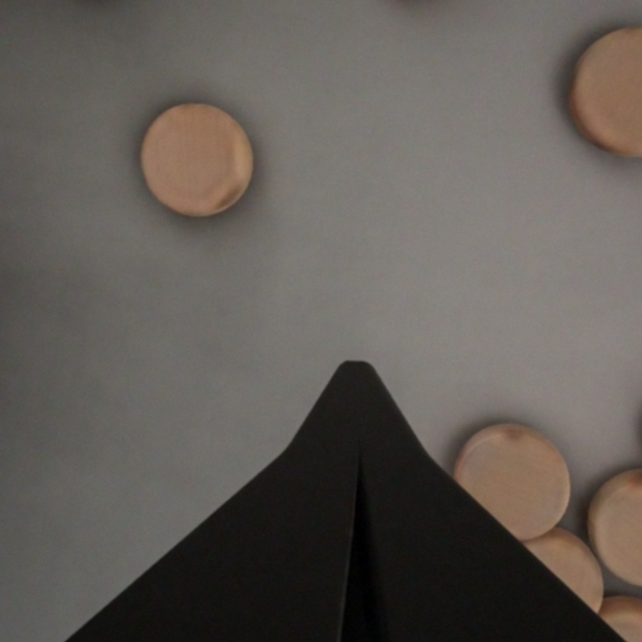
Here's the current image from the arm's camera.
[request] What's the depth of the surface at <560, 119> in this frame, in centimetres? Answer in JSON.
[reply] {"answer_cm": 18.1}
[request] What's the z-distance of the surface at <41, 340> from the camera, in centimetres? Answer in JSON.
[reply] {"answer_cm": 21.1}
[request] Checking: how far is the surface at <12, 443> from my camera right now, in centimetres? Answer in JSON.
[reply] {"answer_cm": 21.7}
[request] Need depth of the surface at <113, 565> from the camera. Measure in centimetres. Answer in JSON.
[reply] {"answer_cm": 21.7}
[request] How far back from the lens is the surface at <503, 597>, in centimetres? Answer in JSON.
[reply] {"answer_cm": 5.7}
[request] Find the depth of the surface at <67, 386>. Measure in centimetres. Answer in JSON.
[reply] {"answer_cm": 21.2}
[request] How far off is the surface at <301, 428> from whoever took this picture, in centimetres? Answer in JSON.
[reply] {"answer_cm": 8.8}
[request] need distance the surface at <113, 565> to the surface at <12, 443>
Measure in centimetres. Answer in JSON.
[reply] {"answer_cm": 4.3}
